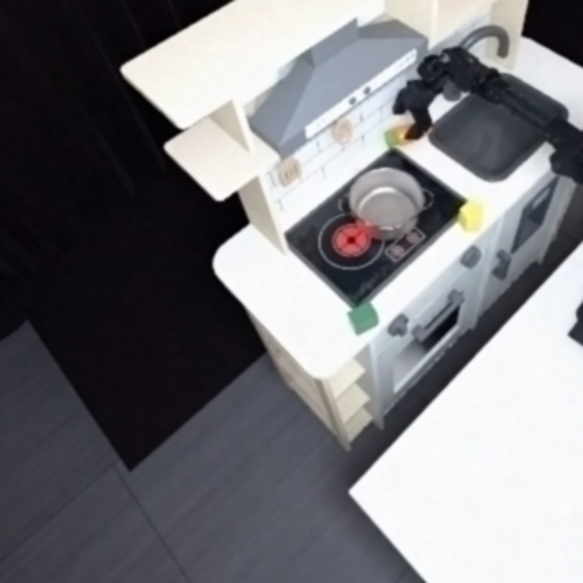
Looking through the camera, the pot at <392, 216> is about 0.96 m away.
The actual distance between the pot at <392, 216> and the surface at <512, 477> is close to 0.44 m.
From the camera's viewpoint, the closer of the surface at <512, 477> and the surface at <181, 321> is the surface at <512, 477>.
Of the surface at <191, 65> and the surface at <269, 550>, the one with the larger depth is the surface at <269, 550>.
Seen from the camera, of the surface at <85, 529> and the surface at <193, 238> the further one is the surface at <193, 238>.
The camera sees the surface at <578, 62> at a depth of 1.75 m.
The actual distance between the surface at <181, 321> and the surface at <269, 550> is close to 0.58 m.
